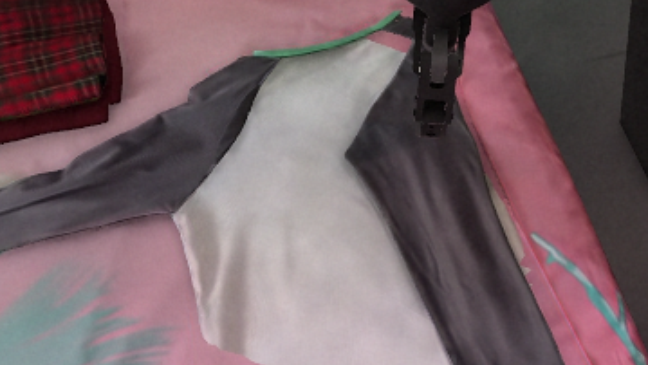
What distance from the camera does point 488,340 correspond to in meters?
0.864

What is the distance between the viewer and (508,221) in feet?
3.055

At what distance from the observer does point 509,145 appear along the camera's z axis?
98.3 centimetres

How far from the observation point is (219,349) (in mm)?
912

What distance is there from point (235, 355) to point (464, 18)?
353 millimetres

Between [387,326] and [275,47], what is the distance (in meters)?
0.354

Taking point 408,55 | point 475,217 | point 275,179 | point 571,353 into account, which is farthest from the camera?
point 408,55

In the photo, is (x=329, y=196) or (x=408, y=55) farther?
(x=408, y=55)

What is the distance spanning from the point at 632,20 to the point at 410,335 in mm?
788

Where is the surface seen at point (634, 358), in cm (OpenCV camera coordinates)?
(23.8, 13.5, 84.3)

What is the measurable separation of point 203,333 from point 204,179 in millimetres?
159

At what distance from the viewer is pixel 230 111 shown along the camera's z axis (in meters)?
1.062

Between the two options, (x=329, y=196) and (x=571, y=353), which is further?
(x=329, y=196)

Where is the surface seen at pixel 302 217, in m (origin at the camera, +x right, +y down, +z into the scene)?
(-0.019, 0.031, 0.964)

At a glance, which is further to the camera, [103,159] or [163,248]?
[103,159]

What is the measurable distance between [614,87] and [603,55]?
7.3cm

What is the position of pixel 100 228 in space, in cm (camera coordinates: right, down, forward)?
(-20.7, 4.2, 100.7)

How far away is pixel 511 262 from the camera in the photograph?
90.5 cm

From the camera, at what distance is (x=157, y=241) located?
987 mm

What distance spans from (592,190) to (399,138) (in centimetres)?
70.6

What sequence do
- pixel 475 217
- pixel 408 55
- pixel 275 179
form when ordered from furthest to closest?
pixel 408 55 > pixel 275 179 > pixel 475 217

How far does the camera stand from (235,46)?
112.5cm

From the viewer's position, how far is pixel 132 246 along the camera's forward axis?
3.240 ft
